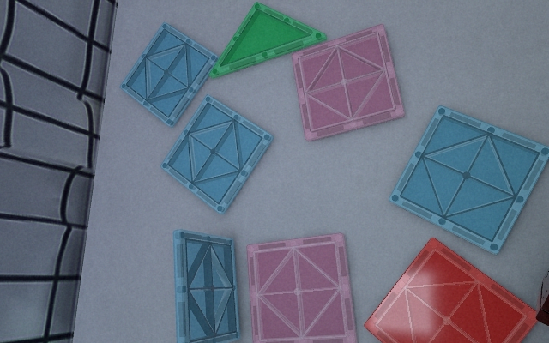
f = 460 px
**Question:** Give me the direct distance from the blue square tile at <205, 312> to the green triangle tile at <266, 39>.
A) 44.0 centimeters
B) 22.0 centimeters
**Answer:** B

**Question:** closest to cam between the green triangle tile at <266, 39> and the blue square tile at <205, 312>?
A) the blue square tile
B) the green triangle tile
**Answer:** A

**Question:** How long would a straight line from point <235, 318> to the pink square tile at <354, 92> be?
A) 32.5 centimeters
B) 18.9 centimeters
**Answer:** B

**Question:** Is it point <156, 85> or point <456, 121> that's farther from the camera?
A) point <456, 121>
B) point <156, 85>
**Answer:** B

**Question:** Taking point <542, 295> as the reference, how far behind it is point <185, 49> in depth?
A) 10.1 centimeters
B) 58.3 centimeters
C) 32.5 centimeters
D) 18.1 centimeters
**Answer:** D

